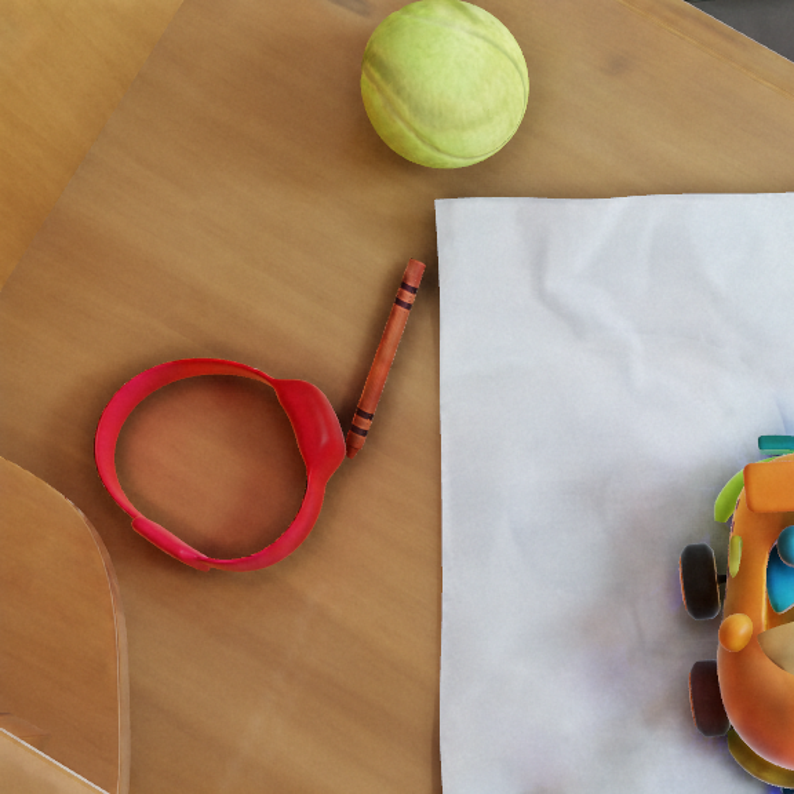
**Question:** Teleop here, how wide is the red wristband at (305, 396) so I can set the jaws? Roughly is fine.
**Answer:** 9 centimeters.

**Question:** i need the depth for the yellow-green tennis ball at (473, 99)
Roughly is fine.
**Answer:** 77 centimeters.

